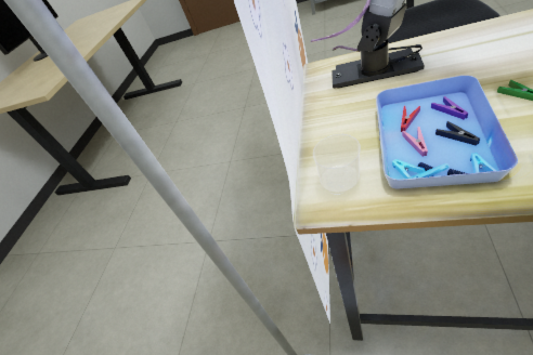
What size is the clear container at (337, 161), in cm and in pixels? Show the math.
Actual span ~ 10.6 cm
Edge pixels: (336, 134), (336, 192)
Span in pixels = 192 - 134 = 58 px
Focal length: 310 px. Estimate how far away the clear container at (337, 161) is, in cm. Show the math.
Distance = focal length * actual span / span in pixels = 310 * 10.6 / 58 = 56.7 cm
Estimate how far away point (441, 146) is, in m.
0.566
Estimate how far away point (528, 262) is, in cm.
108.3
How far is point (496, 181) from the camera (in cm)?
48.9
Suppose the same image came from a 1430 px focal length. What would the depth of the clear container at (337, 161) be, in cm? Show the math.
Distance = focal length * actual span / span in pixels = 1430 * 10.6 / 58 = 261.3 cm
